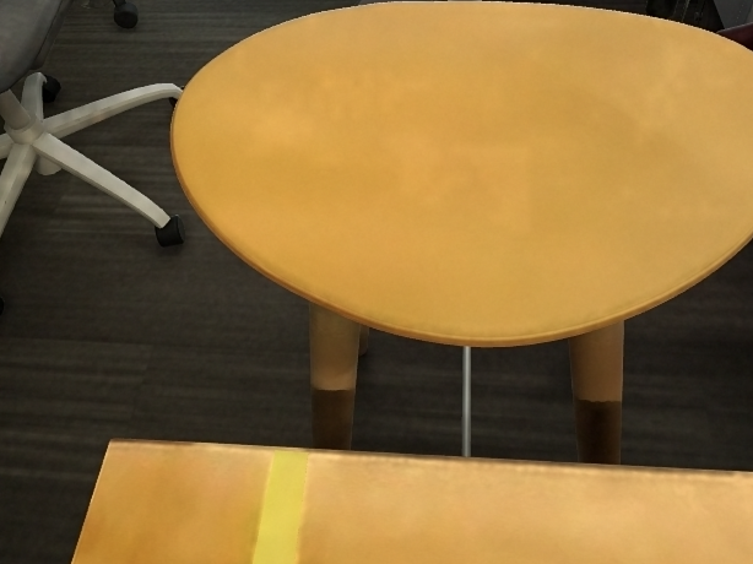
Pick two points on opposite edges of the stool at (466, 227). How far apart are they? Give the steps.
Physical size ≈ 33.5 cm
Endpoints: (197, 214), (746, 242)
Size in the image = √((746 − 197)² + (242 − 214)²) = 550 px
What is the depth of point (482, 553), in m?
0.358
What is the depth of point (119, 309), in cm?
136.9
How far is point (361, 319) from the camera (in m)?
0.415
